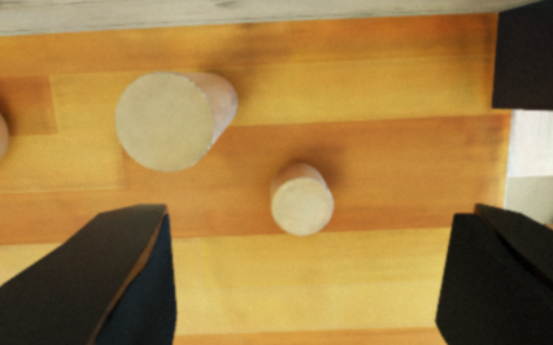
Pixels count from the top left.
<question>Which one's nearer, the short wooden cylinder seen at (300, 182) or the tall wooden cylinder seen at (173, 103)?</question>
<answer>the tall wooden cylinder</answer>
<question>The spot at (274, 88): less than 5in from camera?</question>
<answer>no</answer>
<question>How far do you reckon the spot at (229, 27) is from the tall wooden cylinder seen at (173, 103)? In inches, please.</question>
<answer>3.8in</answer>
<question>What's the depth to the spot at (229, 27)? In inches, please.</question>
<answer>7.6in</answer>
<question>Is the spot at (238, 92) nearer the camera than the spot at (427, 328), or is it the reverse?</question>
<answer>the spot at (238, 92)</answer>
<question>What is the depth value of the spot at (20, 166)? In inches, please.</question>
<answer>8.2in</answer>
